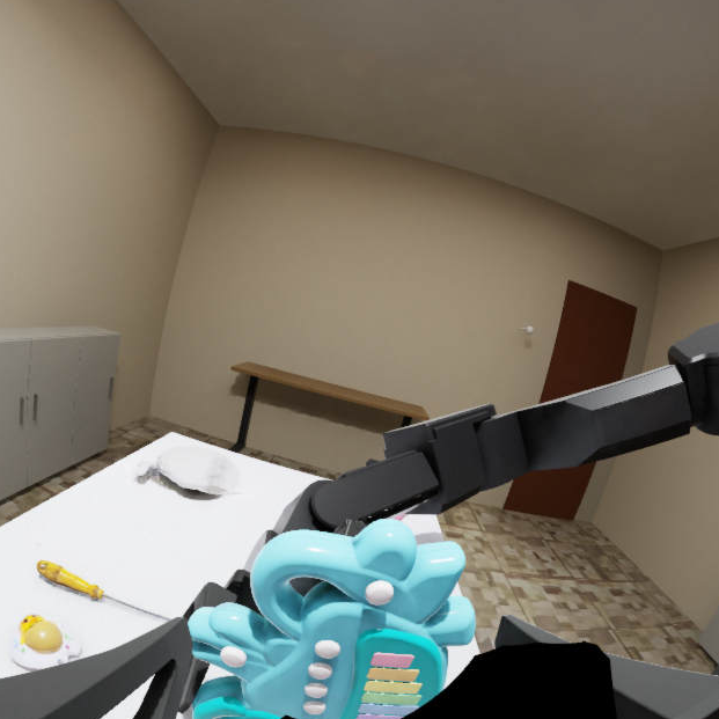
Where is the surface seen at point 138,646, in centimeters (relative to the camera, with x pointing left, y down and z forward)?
(5.4, 7.2, 6.9)

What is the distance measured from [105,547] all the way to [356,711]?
1.310 feet

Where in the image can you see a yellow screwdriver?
[56, 571]

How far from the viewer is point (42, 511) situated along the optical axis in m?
0.379

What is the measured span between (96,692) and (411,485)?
359mm

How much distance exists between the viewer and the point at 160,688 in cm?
7.5

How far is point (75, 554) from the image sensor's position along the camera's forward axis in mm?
339

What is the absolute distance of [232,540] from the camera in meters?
0.494

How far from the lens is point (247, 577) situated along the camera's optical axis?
22.5 cm

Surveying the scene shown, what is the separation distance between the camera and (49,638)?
0.638ft

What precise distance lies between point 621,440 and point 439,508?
0.746 feet

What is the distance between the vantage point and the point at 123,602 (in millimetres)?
296

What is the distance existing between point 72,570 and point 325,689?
36.4 centimetres

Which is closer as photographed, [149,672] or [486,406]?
[149,672]

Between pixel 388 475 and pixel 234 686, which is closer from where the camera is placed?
pixel 234 686

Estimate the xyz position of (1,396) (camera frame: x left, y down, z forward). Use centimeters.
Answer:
(160.5, 16.2, 126.9)

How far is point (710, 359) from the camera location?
1.055 feet

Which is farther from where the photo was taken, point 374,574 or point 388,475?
point 388,475

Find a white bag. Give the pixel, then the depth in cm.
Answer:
(189, 466), 58.2 cm
